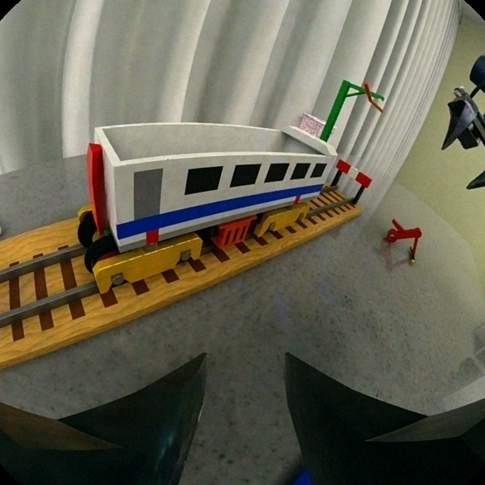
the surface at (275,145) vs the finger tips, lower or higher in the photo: Higher.
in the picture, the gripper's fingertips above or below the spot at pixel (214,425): Above.
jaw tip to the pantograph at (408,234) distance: 32.5 centimetres.
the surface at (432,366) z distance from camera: 14.3 centimetres.
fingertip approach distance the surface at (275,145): 13.6 centimetres.
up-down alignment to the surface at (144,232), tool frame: Up 5.3 centimetres.
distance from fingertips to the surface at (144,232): 7.6 centimetres.
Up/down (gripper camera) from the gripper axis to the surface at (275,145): Up.
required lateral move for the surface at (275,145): Right.
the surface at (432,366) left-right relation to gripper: Right.
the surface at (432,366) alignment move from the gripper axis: Right 18.6 centimetres / down 7.7 centimetres.
